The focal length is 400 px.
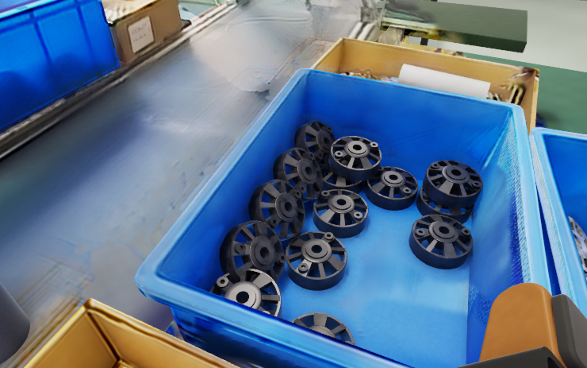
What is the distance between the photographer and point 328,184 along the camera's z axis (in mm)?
574

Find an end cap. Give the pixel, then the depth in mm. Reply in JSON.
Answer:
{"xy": [321, 248], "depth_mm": 473}

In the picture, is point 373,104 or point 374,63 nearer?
point 373,104

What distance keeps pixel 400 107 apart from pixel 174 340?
41.1 cm

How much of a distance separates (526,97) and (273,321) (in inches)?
25.44

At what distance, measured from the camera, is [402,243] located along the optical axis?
1.701ft

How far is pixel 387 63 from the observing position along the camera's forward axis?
0.80m

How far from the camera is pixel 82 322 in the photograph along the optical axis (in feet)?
1.09

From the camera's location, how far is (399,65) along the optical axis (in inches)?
31.18

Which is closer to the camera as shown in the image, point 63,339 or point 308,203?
point 63,339

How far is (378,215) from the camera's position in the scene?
0.56m

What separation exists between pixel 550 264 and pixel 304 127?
345 mm

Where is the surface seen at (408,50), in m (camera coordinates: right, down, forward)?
(0.220, -0.256, 0.768)

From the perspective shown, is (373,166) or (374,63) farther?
(374,63)

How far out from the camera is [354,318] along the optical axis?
438 millimetres

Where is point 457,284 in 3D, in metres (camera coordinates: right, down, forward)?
(0.193, 0.119, 0.471)

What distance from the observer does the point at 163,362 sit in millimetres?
341

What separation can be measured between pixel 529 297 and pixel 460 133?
1.605ft
